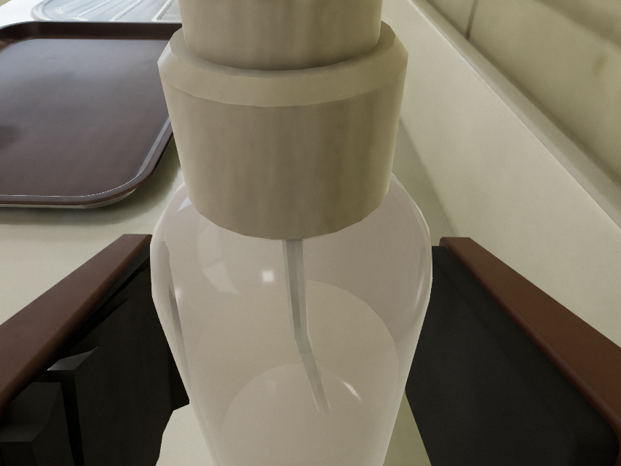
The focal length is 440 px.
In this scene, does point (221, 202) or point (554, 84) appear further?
point (554, 84)

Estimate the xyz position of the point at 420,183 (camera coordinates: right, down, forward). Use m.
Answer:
(0.088, -0.039, 0.352)

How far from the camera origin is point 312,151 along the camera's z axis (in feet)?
0.108

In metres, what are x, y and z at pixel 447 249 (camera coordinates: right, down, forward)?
(0.019, 0.002, 0.060)

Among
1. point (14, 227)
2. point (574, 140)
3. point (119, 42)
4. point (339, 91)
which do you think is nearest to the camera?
point (339, 91)

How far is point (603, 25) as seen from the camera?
7.35 inches

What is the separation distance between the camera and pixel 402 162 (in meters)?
0.377

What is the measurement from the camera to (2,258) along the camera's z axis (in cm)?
27.6

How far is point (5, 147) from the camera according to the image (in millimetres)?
373

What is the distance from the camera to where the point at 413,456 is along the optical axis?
0.631ft

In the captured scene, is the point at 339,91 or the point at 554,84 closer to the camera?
the point at 339,91

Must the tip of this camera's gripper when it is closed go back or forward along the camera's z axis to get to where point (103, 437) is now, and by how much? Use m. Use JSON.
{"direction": "back", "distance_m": 0.027}

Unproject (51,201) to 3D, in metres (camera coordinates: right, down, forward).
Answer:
(-0.175, -0.021, 0.288)

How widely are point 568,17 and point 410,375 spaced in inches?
8.49

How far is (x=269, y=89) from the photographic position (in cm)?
3.0

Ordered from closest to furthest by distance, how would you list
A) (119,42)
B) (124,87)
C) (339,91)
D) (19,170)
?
(339,91) < (19,170) < (124,87) < (119,42)

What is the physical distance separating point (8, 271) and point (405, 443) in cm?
25.2

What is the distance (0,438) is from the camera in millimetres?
27

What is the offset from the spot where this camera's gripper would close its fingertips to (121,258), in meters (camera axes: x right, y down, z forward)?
(-0.021, -0.010, -0.014)

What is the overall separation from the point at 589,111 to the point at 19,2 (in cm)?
90.5

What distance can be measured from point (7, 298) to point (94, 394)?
269mm

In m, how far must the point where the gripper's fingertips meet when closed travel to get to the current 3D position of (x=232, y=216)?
0.031

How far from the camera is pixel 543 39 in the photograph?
0.749ft

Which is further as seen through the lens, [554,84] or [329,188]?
[554,84]

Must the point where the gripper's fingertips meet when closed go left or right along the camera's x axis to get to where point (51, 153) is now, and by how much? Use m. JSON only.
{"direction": "left", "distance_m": 0.220}

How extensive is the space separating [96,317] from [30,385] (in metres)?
0.010

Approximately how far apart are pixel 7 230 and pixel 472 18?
1.169 ft
